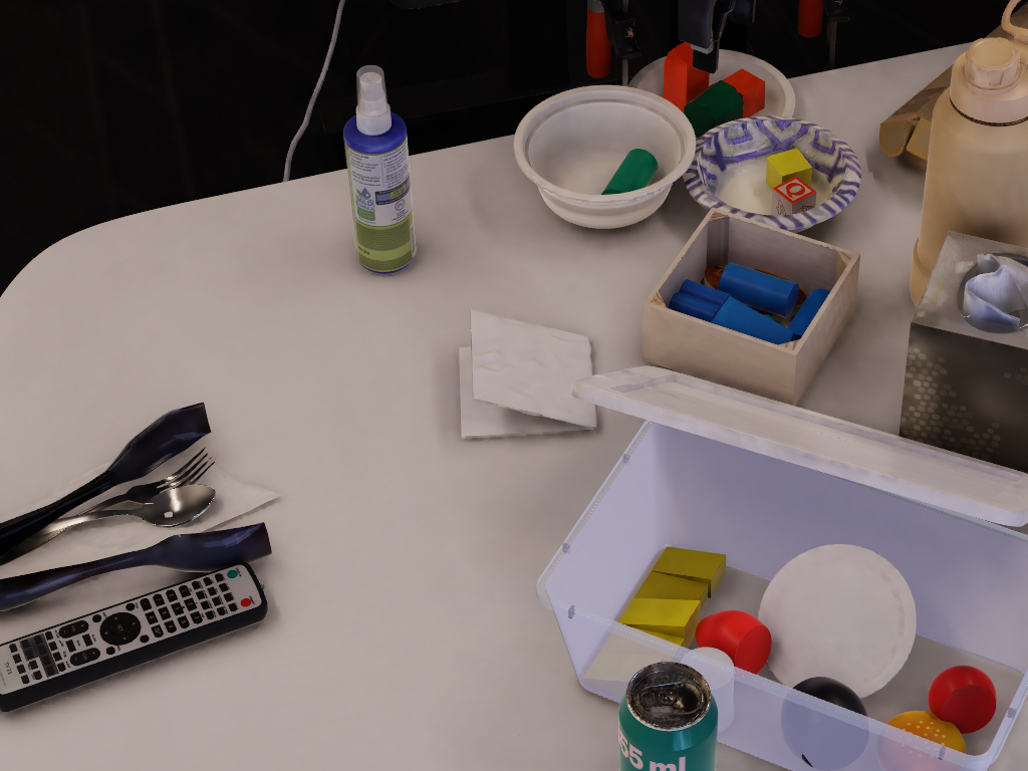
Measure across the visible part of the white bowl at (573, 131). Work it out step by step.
True span ≈ 14.5 cm
Opposite edges: (542, 197), (671, 102)
Span in pixels = sqrt((671 - 542)^2 + (197 - 102)^2) = 160 px
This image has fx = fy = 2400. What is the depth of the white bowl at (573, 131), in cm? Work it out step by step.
Distance = focal length * true span / span in pixels = 2400 * 14.5 / 160 = 217.5 cm
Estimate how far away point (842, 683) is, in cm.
167.4
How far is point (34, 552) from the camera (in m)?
1.808
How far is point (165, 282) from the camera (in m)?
2.020
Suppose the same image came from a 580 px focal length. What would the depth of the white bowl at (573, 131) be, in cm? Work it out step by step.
Distance = focal length * true span / span in pixels = 580 * 14.5 / 160 = 52.6 cm
